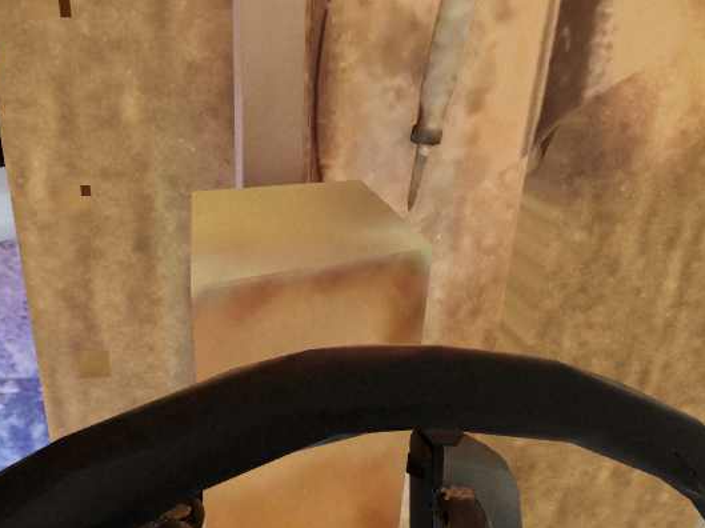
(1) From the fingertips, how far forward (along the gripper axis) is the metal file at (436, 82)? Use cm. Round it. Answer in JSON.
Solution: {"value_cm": 28}
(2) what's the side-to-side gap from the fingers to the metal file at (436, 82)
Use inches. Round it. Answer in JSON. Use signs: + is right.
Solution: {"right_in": 5}
